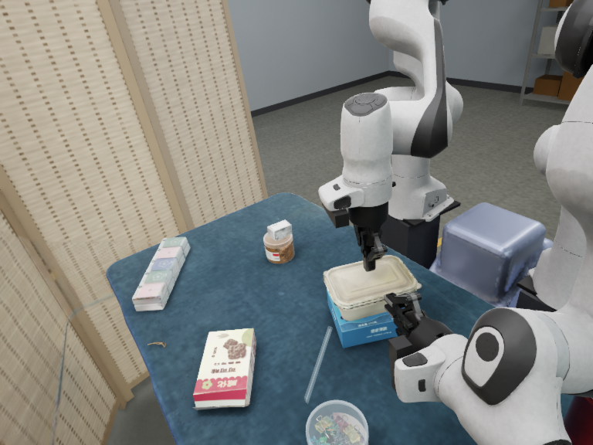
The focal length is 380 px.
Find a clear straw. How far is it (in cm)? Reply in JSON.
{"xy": [309, 388], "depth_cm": 72.9}
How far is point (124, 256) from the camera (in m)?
1.431
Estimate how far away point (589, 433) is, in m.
0.542
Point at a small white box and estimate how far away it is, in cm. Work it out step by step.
Pixel: (276, 230)
Edges: (268, 234), (291, 225)
Span in the image = sqrt((291 - 268)^2 + (234 - 225)^2) = 25 px
Physical span: about 7.1 cm
Depth = focal length * physical span / span in the image = 380 * 7.1 / 25 = 107.9 cm
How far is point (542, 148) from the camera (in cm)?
72.1
